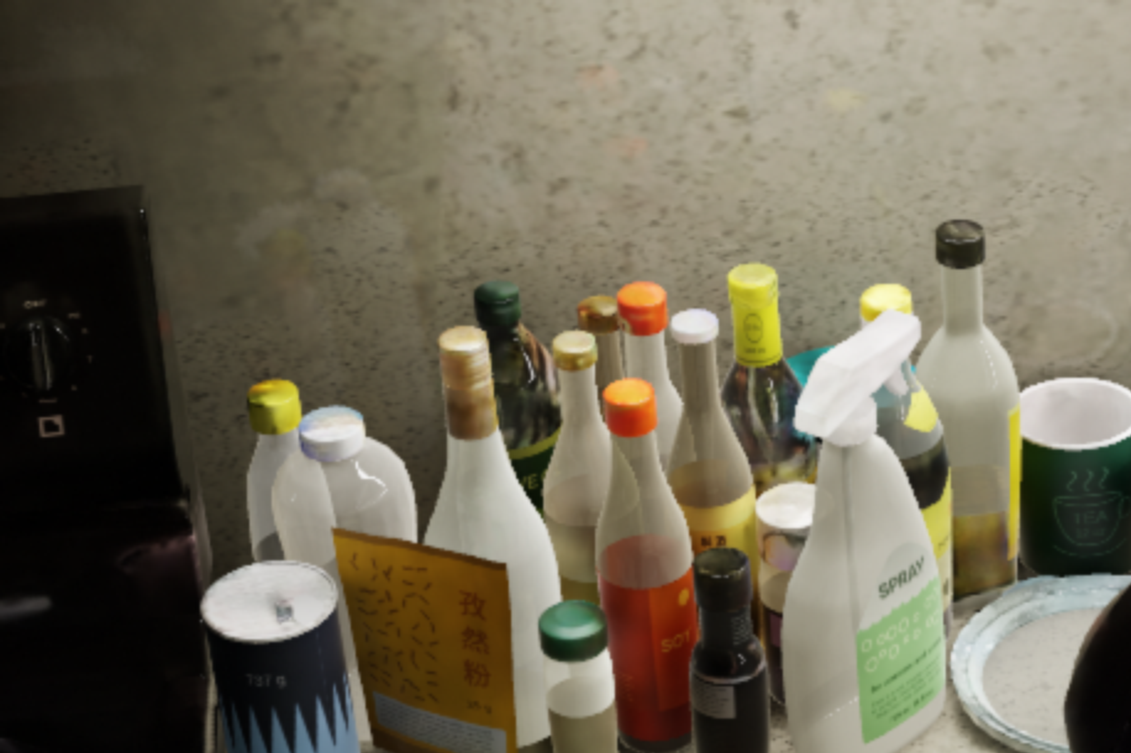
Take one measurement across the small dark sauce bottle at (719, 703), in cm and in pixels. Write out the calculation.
True span ≈ 4.7 cm
Edges: (691, 705), (770, 700)
Span in pixels = sqrt((770 - 691)^2 + (705 - 700)^2) = 79 px
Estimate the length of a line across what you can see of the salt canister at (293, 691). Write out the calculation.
True span ≈ 7.9 cm
Edges: (219, 705), (350, 681)
Span in pixels = sqrt((350 - 219)^2 + (705 - 681)^2) = 133 px
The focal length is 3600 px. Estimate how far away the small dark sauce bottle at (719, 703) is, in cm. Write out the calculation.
Distance = focal length * true span / span in pixels = 3600 * 4.7 / 79 = 214.2 cm
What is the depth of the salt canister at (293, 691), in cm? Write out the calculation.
Distance = focal length * true span / span in pixels = 3600 * 7.9 / 133 = 213.8 cm
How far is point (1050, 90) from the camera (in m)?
2.231
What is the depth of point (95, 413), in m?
2.164
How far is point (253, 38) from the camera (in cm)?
218.5
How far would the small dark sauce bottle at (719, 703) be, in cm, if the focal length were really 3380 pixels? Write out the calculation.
Distance = focal length * true span / span in pixels = 3380 * 4.7 / 79 = 201.1 cm
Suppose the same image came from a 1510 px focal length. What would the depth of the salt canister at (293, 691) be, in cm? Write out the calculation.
Distance = focal length * true span / span in pixels = 1510 * 7.9 / 133 = 89.7 cm
